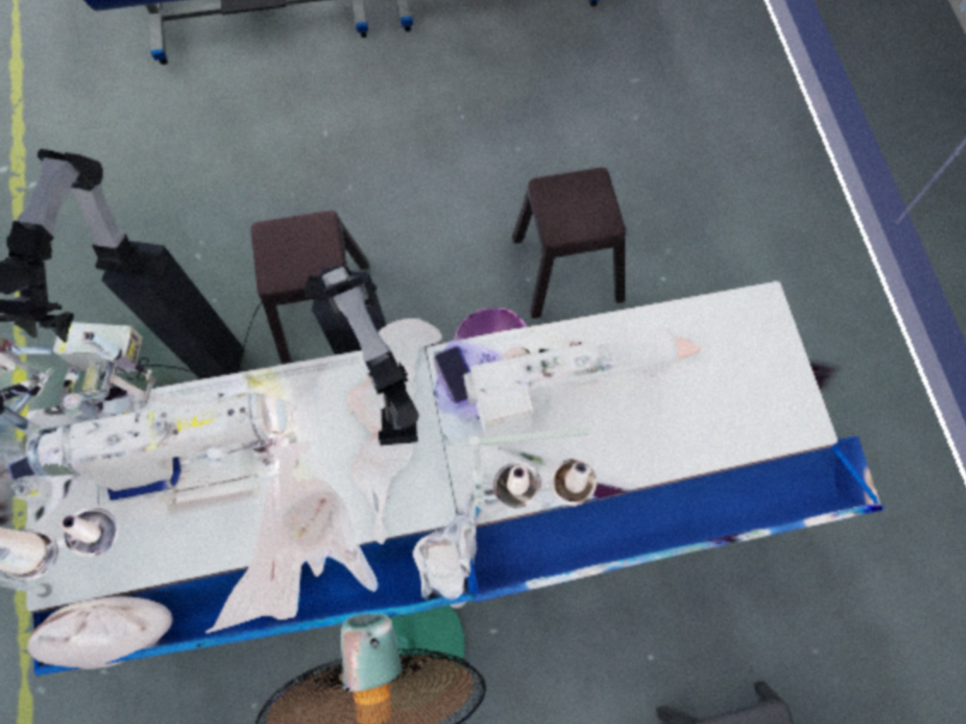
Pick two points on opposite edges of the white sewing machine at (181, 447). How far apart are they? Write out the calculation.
True size: about 52.6 cm
Opposite edges: (43, 470), (272, 433)
Size in pixels = sqrt((272 - 43)^2 + (470 - 433)^2) = 232 px
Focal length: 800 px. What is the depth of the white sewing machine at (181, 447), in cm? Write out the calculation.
Distance from the camera = focal length * true size / size in pixels = 800 * 52.6 / 232 = 181.4 cm
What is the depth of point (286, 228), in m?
2.735
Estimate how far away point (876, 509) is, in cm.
218.6
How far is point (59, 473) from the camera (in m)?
1.885
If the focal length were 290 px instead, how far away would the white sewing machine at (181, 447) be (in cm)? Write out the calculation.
Distance from the camera = focal length * true size / size in pixels = 290 * 52.6 / 232 = 65.8 cm
